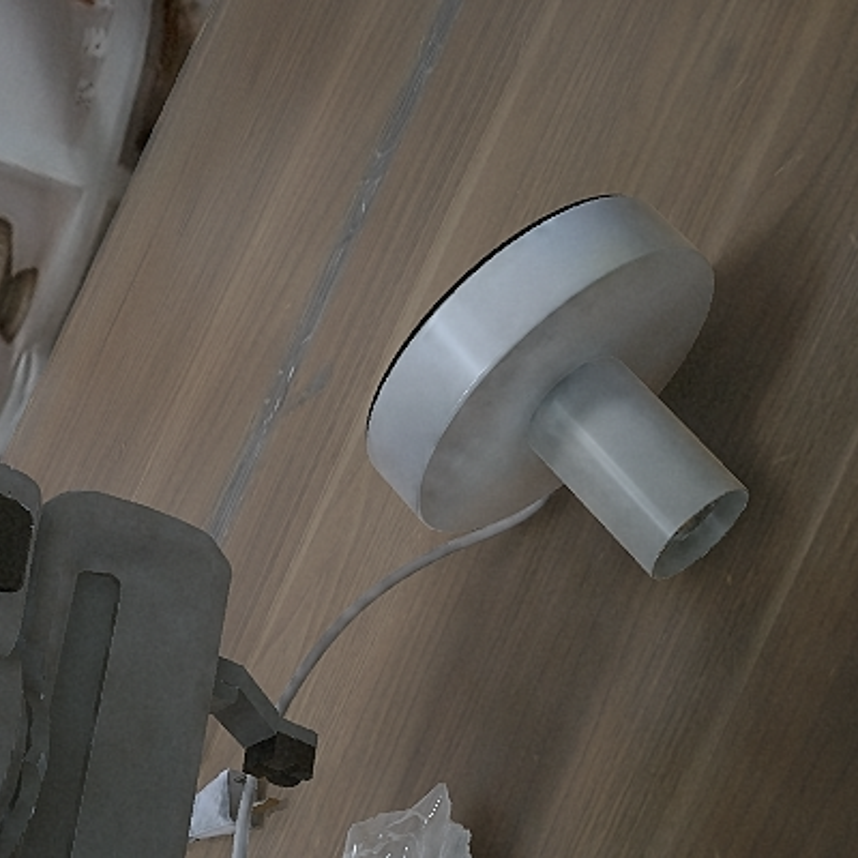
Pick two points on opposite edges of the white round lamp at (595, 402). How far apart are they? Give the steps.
Real size ~ 11.1 cm
Edges: (467, 531), (713, 285)
Size in the image = sqrt((713 - 467)**2 + (531 - 285)**2) = 348 px
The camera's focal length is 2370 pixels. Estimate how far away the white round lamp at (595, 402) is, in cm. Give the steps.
Depth = focal length * real size / size in the image = 2370 * 11.1 / 348 = 75.6 cm
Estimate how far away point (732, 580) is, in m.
0.72
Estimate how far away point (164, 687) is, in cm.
71.5
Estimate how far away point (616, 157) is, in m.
0.87
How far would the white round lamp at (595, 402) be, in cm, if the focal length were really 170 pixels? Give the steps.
Depth = focal length * real size / size in the image = 170 * 11.1 / 348 = 5.4 cm
